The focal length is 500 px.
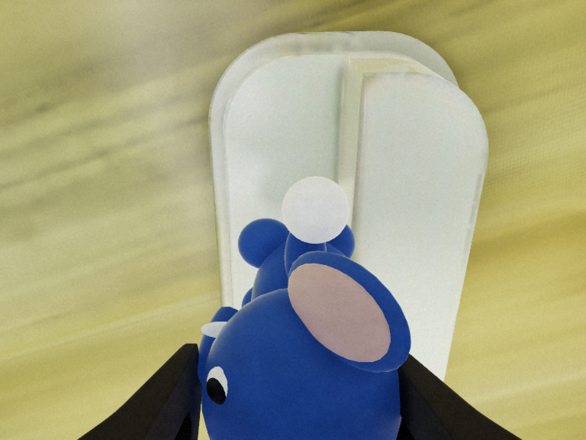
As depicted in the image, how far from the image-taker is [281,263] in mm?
124

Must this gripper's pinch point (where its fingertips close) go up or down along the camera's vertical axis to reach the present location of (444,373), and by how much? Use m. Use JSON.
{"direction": "down", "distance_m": 0.024}

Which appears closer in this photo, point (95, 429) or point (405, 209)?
point (95, 429)

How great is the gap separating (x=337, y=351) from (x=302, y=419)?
0.014 metres

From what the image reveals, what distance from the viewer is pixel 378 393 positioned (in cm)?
9.1

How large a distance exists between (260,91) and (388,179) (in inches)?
2.19

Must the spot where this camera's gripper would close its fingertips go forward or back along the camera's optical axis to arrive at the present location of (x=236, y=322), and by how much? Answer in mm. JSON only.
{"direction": "back", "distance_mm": 18}

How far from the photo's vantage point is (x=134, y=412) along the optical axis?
0.077m

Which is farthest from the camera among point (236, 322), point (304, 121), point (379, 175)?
point (304, 121)

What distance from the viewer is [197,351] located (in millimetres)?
110

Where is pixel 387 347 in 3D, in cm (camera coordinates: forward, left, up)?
(7.3, -1.4, -1.8)

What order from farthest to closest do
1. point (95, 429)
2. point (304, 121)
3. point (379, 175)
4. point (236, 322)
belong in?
point (304, 121)
point (379, 175)
point (236, 322)
point (95, 429)

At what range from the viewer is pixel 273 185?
189 millimetres

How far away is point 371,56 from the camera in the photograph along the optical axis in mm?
162

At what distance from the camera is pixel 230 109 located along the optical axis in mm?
175

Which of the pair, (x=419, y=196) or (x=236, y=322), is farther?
(x=419, y=196)

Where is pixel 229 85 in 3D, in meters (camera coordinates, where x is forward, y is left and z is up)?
(0.177, 0.023, 0.048)

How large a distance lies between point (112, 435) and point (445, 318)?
131mm

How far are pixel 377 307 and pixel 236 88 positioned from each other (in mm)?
120

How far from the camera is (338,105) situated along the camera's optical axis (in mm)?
176

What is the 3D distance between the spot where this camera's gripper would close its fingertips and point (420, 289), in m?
0.071

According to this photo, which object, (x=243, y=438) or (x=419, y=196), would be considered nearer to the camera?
(x=243, y=438)

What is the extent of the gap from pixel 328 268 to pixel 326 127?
10.7 cm

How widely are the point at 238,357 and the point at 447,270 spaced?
9.8 centimetres

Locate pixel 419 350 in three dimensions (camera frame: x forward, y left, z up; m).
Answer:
(0.182, -0.045, -0.047)

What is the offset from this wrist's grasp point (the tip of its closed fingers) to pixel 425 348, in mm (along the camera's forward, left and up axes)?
(67, -48, -13)

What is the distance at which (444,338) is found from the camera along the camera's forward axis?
0.590ft
